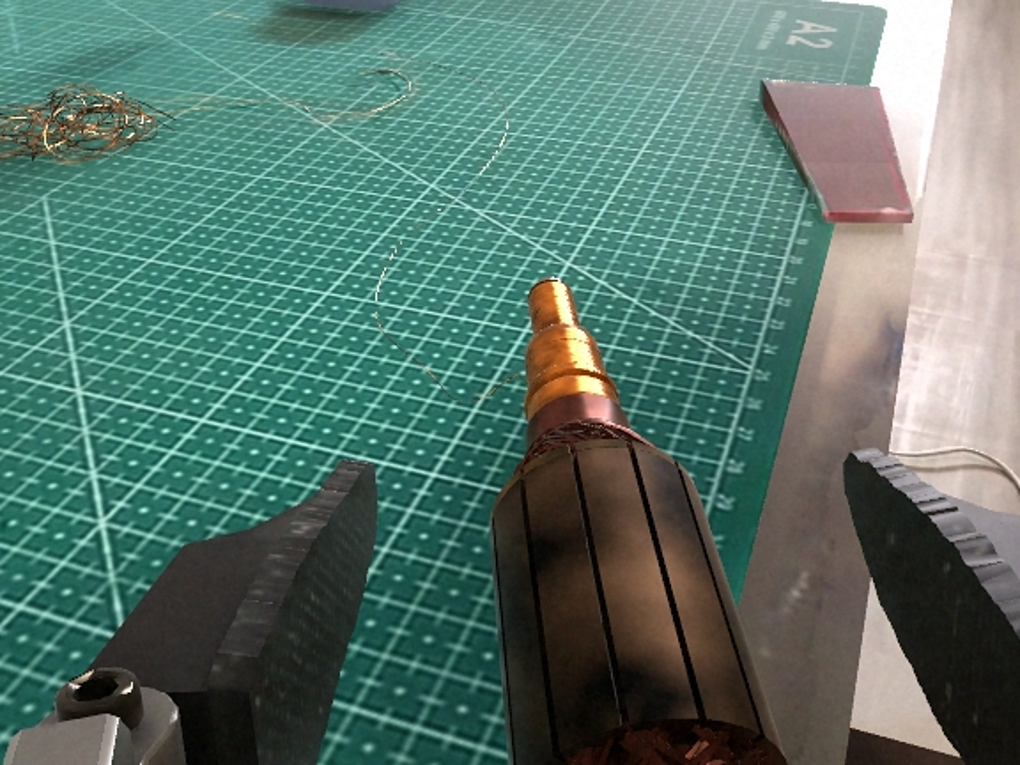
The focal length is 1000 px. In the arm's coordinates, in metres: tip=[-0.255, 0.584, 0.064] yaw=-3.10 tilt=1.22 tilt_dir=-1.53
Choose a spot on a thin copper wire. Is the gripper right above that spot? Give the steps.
Thin copper wire: at (62, 126)
Where the gripper would land: (604, 619)
Gap right in the image ≈ -0.153 m
Gap up in the image ≈ 0.187 m
Image right, in the arm's axes = (cos(yaw), sin(yaw)) = (cos(-3.10), sin(-3.10)) = (-0.999, -0.042)
Image up, in the arm's axes = (-sin(yaw), cos(yaw)) = (0.042, -0.999)
Move = gap right * image right + gap up * image up = -0.153 * (-0.999, -0.042) + 0.187 * (0.042, -0.999) = (0.161, -0.180) m
Goal = tip + move = (-0.255, 0.584) + (0.161, -0.180) = (-0.094, 0.404) m
Distance to move = sqrt(0.161^2 + (-0.180)^2) = 0.241 m
Lined up (within 0.02 m)? 0.241 >= 0.02, so no
